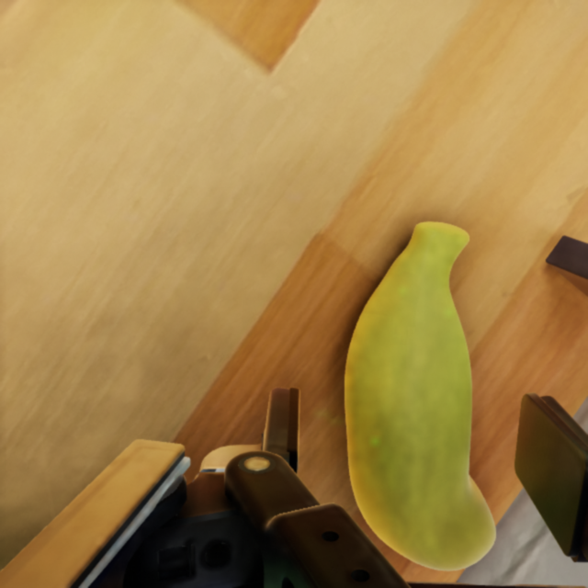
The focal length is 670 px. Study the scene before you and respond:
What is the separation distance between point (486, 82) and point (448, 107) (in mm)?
12

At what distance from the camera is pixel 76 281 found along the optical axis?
5.97 inches

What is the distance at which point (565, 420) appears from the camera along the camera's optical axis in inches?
5.82

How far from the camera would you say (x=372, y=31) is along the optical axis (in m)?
0.155

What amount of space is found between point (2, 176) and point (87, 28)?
0.036 m

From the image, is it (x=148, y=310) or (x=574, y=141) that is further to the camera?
(x=574, y=141)

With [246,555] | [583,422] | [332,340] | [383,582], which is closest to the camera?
[383,582]

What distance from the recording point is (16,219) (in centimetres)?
14.4

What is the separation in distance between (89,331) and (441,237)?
8.6 centimetres

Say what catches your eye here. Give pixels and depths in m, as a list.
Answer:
- yellow banana [394, 395]: 0.152 m

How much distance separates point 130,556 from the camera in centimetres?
10.0

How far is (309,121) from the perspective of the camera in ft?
0.515

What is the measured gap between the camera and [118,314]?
157 millimetres

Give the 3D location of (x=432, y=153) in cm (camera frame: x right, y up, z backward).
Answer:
(3.5, 3.5, -16.9)

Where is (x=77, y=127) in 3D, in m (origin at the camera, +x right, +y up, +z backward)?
(-0.046, 0.036, -0.142)

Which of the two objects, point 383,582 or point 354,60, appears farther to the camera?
point 354,60

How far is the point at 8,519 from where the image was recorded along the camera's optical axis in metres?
0.163

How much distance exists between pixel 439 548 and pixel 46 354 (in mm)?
107
